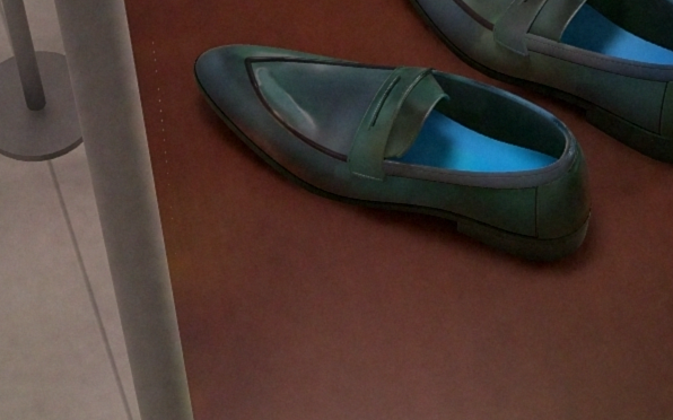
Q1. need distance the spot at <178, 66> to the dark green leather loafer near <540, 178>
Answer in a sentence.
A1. The actual distance between the spot at <178, 66> and the dark green leather loafer near <540, 178> is close to 32 cm.

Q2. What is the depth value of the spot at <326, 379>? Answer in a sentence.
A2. Along the camera's viewing axis, the spot at <326, 379> is 174 cm out.

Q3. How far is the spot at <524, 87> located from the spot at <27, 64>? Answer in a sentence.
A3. The vector from the spot at <524, 87> to the spot at <27, 64> has a length of 94 cm.

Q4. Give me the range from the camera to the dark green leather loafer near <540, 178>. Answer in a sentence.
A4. Looking through the camera, the dark green leather loafer near <540, 178> is about 171 cm away.

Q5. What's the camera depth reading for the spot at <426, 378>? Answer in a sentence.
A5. The camera is separated from the spot at <426, 378> by 174 cm.

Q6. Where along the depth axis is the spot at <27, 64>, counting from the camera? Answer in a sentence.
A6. Along the camera's viewing axis, the spot at <27, 64> is 266 cm out.

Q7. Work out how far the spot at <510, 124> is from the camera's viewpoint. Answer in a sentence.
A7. The spot at <510, 124> has a depth from the camera of 178 cm.

